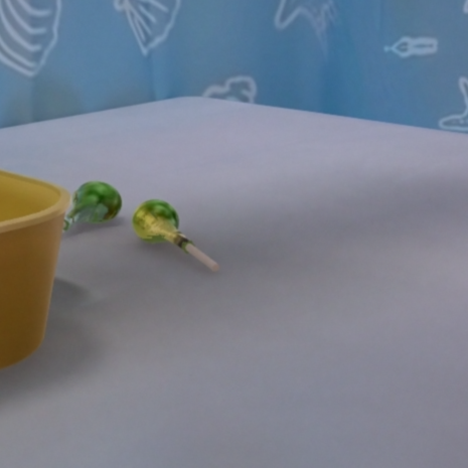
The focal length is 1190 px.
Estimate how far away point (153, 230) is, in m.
0.677
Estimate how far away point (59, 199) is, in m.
0.507
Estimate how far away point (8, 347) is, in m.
0.496
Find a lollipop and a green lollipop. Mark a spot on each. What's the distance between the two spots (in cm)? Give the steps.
Lollipop: pixel (149, 227), depth: about 67.8 cm
Green lollipop: pixel (93, 201), depth: about 71.9 cm
Offset in the image plane: about 3.8 cm
Depth offset = 71.9 - 67.8 = 4.1 cm
Total distance = sqrt(offset in the image plane^2 + depth offset^2) = sqrt(3.8^2 + 4.1^2) = 5.6 cm
